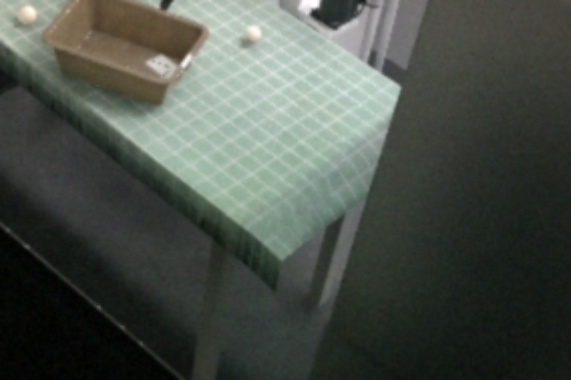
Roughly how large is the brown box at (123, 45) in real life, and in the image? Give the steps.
Real size ≈ 31.4 cm
Opposite edges: (52, 20), (188, 68)
Size in the image = √((188 − 52)² + (68 − 20)²) = 144 px
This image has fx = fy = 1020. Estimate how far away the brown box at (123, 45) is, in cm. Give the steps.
Distance = focal length × real size / size in the image = 1020 × 31.4 / 144 = 222.4 cm
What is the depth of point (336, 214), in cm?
210.6
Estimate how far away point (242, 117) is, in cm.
218.9
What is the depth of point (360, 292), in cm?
203.5
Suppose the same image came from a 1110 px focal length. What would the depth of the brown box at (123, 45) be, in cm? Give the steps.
Distance = focal length × real size / size in the image = 1110 × 31.4 / 144 = 242.0 cm
